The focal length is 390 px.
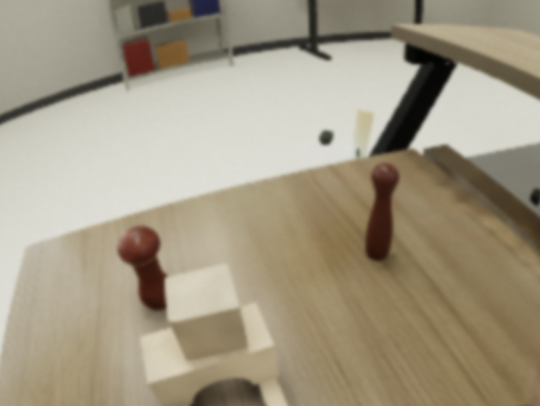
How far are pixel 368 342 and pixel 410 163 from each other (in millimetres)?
223

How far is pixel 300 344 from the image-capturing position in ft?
0.708

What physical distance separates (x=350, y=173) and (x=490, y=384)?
234mm

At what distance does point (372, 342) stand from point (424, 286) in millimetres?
60

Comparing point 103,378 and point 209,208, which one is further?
point 209,208

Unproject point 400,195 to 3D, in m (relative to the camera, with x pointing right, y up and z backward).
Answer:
(0.114, 0.008, -0.332)

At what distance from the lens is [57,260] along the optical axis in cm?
30.3

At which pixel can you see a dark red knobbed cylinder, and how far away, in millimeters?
(139,242), 217 millimeters

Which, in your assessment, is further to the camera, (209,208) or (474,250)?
(209,208)

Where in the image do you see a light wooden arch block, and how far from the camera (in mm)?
[173,372], 162 mm

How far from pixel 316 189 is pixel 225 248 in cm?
10.4

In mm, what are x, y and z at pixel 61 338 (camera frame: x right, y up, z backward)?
(-144, -88, -231)

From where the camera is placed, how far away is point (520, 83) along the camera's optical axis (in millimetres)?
212

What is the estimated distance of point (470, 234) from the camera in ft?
0.928

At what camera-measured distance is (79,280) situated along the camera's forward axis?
27.9 cm

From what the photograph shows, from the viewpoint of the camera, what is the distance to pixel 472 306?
0.735 feet

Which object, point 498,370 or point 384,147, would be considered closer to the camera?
point 498,370

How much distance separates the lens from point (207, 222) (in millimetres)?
324

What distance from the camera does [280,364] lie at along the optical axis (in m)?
0.205
